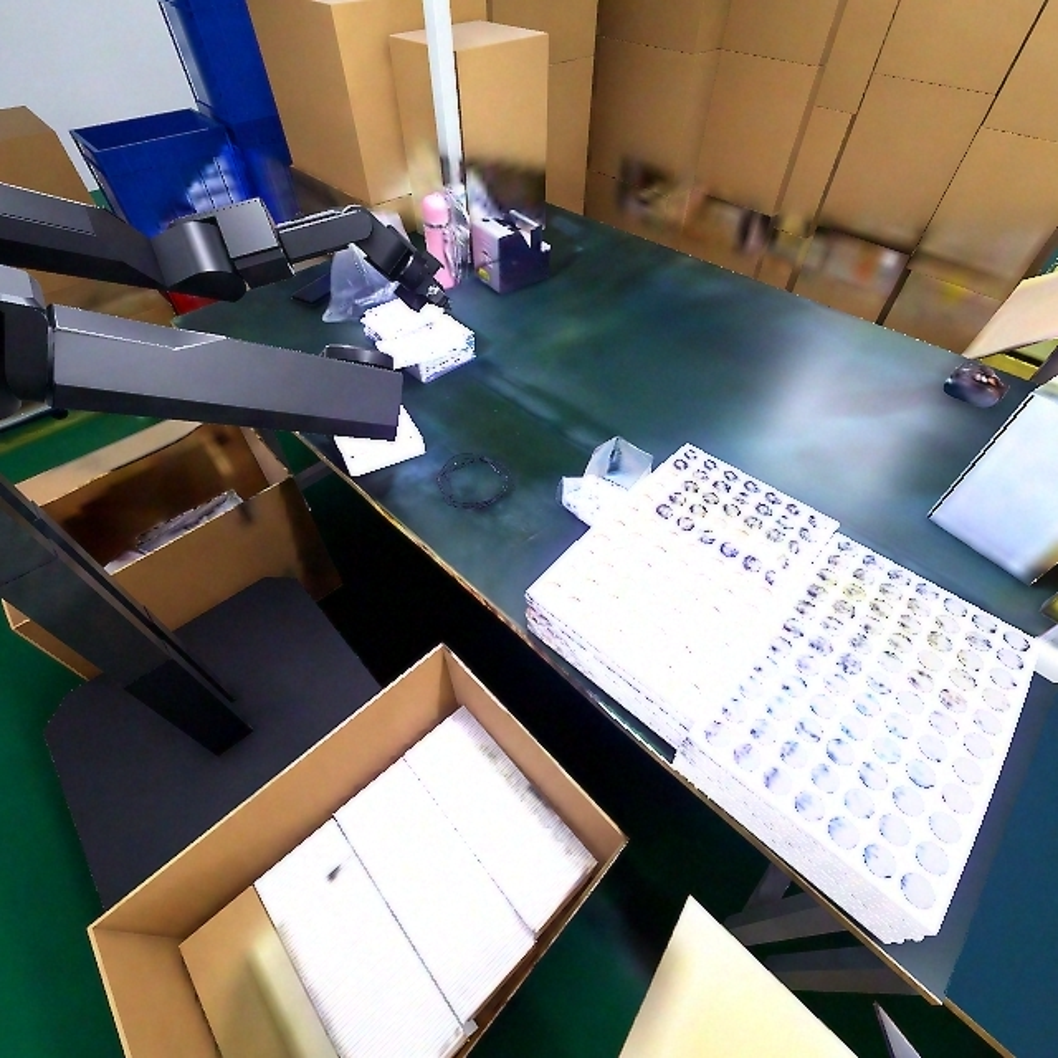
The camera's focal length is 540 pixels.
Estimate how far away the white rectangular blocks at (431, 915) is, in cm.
83.2
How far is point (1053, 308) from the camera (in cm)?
127.4
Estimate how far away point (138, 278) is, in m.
0.812
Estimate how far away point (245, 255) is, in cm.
86.8
